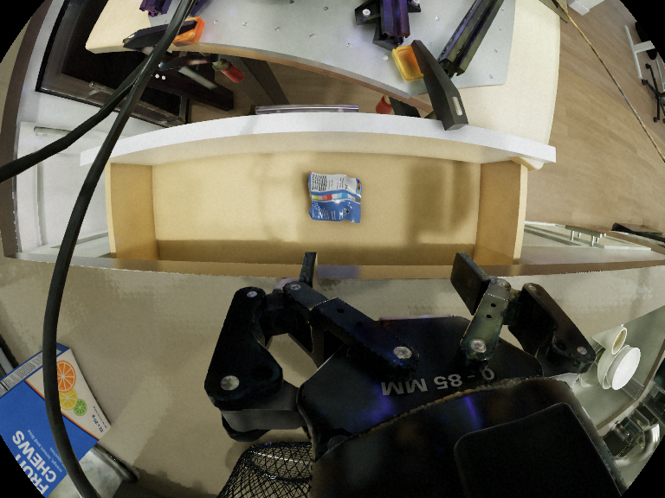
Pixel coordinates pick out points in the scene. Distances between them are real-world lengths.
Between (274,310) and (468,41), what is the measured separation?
0.996 ft

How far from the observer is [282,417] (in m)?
0.065

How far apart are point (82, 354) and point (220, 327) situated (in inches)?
10.77

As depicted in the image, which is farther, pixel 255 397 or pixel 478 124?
pixel 478 124

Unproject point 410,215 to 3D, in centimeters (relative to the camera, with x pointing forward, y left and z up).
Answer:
(36.8, -11.4, 4.9)

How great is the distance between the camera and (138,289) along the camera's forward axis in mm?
209

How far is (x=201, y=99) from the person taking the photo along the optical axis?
812 millimetres

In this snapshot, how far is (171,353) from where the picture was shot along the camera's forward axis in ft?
0.736

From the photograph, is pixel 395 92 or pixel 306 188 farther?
pixel 306 188

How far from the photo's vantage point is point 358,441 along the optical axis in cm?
3.9

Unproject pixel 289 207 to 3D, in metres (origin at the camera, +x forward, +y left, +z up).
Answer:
(0.365, 0.061, 0.058)

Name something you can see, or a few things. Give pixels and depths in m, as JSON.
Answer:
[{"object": "blue sachet", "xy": [326, 189], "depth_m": 0.350}, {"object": "black mesh basket", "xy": [284, 443], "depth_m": 0.242}]

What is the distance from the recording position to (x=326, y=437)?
5.5 cm

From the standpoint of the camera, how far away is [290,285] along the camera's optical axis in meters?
0.112

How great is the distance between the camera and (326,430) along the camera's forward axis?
2.15 inches

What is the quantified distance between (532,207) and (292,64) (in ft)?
4.588

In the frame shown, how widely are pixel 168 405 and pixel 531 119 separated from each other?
22.50 inches
